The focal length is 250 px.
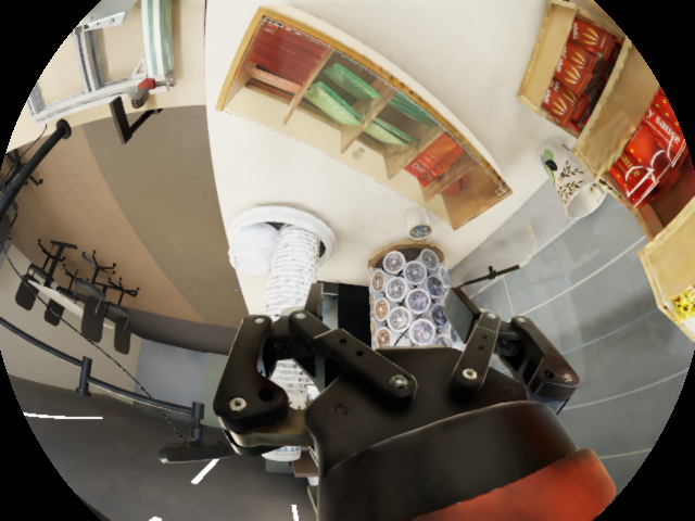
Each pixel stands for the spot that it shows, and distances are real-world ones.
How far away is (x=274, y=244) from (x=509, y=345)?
0.432 m

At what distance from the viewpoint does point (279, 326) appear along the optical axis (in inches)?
4.36

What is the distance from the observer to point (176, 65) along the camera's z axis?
0.900ft

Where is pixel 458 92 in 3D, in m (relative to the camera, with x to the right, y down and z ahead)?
(0.146, -0.220, 0.250)

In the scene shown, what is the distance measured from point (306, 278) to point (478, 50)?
0.431m

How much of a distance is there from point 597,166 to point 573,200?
20.2cm

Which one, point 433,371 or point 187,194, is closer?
point 433,371

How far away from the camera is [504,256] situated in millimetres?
471

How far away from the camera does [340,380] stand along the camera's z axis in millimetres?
78

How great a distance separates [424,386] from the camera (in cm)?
7.5

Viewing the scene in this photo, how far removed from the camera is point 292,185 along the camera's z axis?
400 mm

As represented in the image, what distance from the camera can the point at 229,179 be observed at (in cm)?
37.8

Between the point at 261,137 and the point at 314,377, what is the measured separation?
0.332 metres

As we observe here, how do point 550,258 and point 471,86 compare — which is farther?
point 550,258

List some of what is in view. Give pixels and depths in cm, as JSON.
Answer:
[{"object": "round white tray", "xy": [297, 216], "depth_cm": 44.4}, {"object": "cup lid", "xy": [250, 262], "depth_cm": 44.9}, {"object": "wooden tea bag box", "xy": [293, 100], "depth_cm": 18.7}, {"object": "red chili sauce packet", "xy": [565, 111], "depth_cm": 17.9}, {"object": "wooden tiered condiment organizer", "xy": [602, 154], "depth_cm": 12.8}]

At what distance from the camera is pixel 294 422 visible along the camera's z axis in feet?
0.214

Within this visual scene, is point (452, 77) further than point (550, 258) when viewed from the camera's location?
No

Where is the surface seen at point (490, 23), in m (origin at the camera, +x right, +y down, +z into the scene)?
(0.166, -0.276, 0.156)
